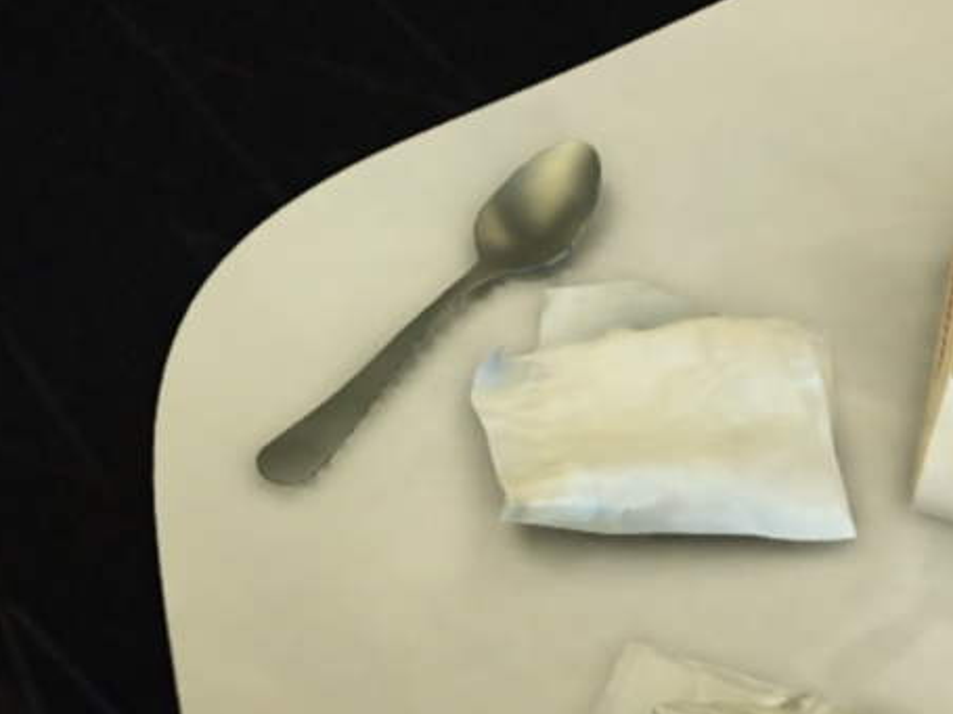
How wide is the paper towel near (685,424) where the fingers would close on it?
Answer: Just about 116 mm.
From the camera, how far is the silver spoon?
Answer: It's roughly 685 mm from the lens.
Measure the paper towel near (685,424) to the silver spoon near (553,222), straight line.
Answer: My estimate is 115 mm.
